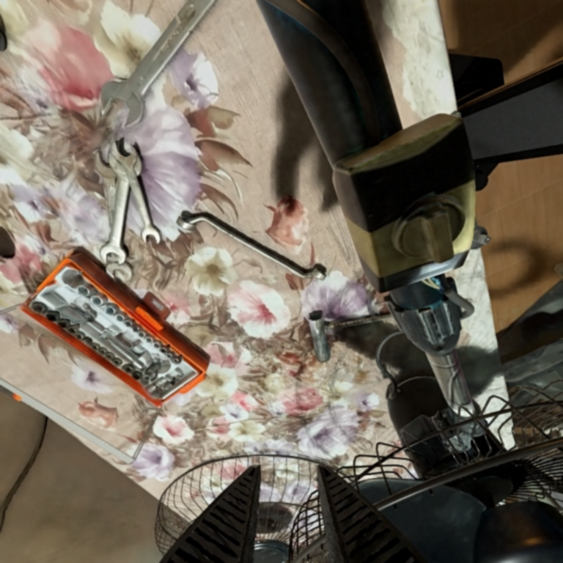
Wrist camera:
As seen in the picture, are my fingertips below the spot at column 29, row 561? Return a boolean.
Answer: false
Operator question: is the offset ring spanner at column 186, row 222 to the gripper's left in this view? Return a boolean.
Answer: true
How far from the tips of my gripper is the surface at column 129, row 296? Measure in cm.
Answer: 31.7cm
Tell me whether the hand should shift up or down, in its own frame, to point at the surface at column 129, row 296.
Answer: up
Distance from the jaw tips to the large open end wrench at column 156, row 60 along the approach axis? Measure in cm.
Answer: 16.2cm
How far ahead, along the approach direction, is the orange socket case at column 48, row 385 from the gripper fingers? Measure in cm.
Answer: 15.5cm
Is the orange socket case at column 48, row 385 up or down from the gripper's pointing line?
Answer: down
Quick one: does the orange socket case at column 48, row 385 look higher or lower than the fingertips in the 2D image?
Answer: higher
